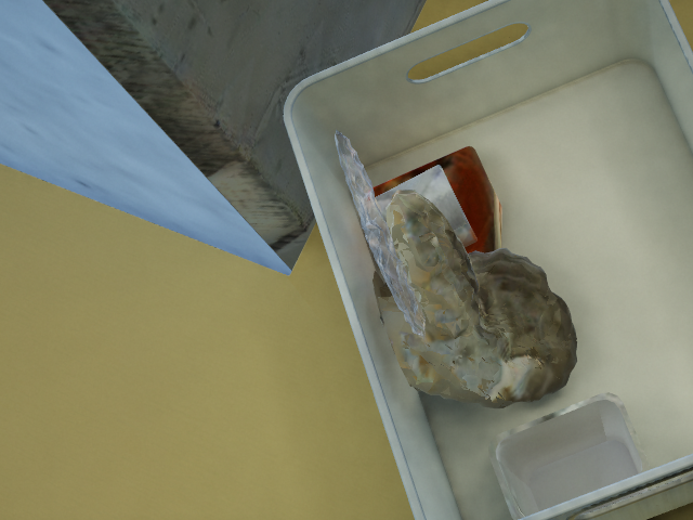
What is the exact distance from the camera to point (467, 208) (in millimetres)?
1257

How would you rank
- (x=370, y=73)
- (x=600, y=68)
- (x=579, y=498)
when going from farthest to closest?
1. (x=600, y=68)
2. (x=370, y=73)
3. (x=579, y=498)

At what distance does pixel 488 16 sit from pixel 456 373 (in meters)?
0.276

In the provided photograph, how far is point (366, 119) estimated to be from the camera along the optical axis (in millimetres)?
1272

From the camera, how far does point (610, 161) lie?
4.205ft

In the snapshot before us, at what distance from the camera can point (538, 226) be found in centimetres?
127.9

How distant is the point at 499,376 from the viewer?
1.129 m

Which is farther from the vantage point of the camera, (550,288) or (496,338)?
(550,288)

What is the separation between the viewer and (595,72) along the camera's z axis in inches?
51.60

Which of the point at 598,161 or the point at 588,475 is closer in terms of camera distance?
the point at 588,475

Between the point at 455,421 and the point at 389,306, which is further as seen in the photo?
the point at 455,421

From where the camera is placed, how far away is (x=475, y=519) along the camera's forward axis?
1.210 meters

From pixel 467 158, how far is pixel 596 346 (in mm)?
182

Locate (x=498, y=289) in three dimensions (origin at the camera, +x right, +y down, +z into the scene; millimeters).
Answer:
(113, 22, 1178)

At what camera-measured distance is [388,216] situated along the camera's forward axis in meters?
1.132

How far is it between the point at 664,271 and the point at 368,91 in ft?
0.889

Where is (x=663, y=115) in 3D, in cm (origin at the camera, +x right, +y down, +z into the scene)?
(25.7, -11.7, 128.3)

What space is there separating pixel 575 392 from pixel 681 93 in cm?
24.3

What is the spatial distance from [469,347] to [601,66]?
1.041 feet

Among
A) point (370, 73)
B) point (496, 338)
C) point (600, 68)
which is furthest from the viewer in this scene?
point (600, 68)

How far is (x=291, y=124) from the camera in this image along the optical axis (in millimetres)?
1193

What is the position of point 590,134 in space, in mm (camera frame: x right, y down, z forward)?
(200, -102, 1295)

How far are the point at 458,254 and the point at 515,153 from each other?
0.198 m
